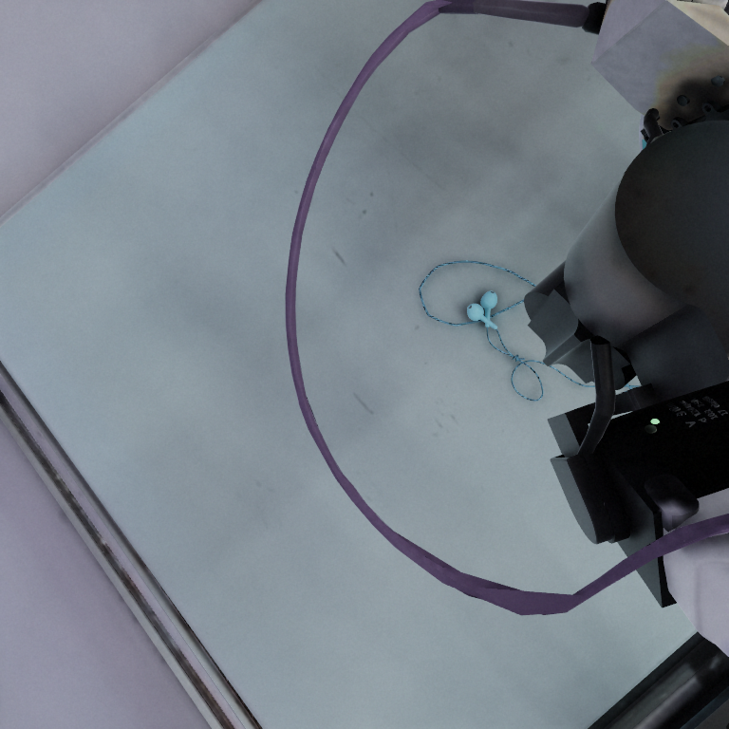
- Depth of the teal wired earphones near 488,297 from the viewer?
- Approximately 47.8 cm.
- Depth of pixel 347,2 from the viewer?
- Approximately 55.2 cm.
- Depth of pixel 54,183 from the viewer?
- Approximately 56.1 cm.
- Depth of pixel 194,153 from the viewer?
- Approximately 54.8 cm.
